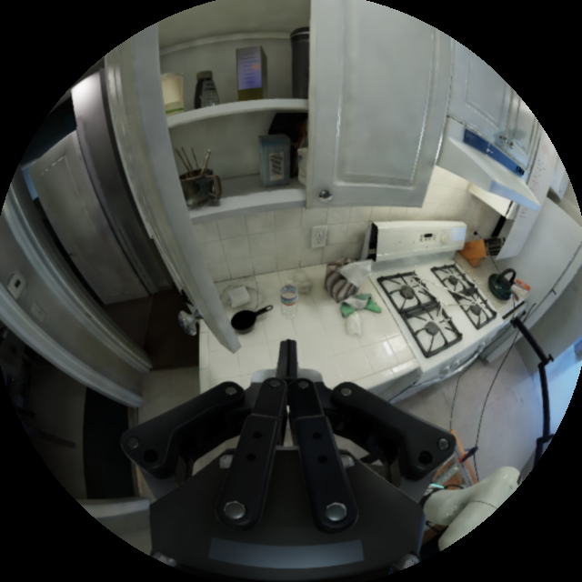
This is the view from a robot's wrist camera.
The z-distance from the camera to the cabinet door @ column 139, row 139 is 6.0 centimeters.
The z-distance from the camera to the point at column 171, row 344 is 168.8 centimeters.
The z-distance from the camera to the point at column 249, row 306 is 84.3 centimeters.
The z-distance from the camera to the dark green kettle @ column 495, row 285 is 82.5 centimeters.
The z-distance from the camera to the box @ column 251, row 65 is 24.8 centimeters.
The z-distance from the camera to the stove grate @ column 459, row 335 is 69.1 centimeters.
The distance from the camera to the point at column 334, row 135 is 32.7 centimeters.
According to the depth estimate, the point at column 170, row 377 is 146.7 centimeters from the camera.
